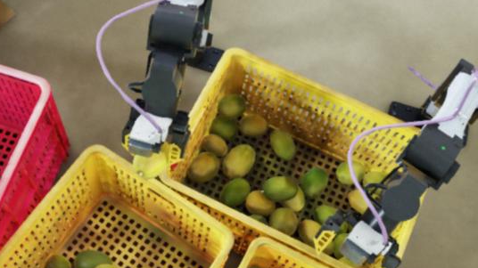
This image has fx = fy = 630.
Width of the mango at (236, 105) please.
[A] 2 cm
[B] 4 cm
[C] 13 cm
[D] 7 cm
[D] 7 cm

